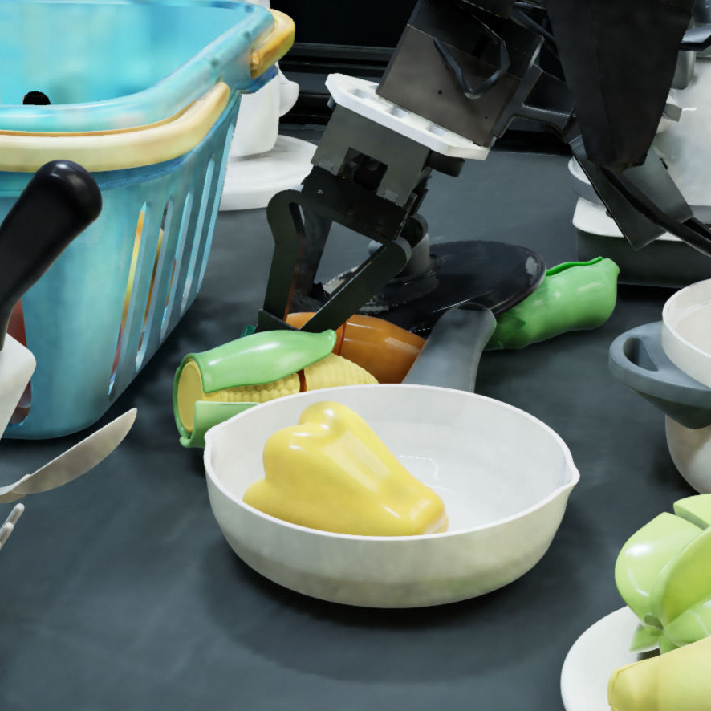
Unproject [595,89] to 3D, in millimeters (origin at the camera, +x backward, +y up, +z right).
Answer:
(-266, 45, 41)

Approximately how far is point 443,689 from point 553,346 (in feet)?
0.88

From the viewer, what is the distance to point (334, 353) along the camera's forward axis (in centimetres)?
59.6

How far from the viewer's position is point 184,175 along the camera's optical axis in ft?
2.00

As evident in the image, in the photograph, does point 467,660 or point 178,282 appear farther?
point 178,282

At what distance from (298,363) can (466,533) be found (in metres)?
0.12

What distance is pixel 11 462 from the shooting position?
56.7cm

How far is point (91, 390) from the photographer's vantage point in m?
0.57

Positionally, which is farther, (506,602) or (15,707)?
(506,602)

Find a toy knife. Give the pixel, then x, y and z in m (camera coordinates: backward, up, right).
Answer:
(43, 214), at (-0.353, 0.032, -0.070)

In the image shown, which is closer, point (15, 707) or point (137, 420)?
point (15, 707)

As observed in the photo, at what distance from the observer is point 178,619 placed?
0.47 meters

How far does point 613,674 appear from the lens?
1.312ft

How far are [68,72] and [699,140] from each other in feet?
0.96

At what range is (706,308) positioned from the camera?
1.899 ft

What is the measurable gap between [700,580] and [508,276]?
0.27 meters

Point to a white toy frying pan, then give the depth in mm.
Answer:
(444, 434), 549 mm

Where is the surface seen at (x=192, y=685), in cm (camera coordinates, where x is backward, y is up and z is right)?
(-43.6, -9.1, -4.5)

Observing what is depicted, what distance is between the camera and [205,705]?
427 millimetres
